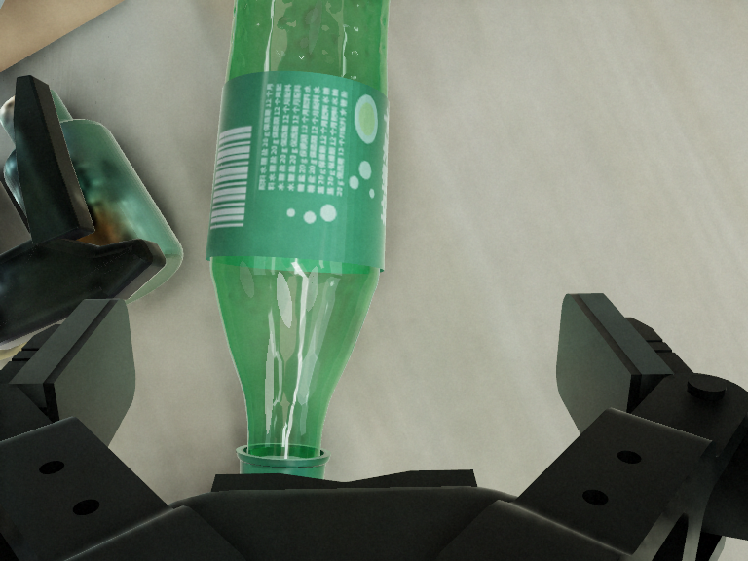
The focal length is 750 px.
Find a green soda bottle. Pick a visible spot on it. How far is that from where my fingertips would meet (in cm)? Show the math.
Where the fingertips would meet: at (347, 328), depth ≈ 15.5 cm
Green soda bottle: at (320, 261), depth ≈ 23.5 cm
Forward = object depth − fingertip depth = 23.5 − 15.5 = 8.0 cm
Right of the fingertips ≈ -1.1 cm
Down from the fingertips ≈ -1.6 cm
Total distance = √(forward² + right² + down²) = √(8.0² + (-1.1)² + (-1.6)²) = 8.2 cm
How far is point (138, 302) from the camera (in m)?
0.303
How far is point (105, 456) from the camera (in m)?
0.081
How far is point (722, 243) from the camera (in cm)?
26.9
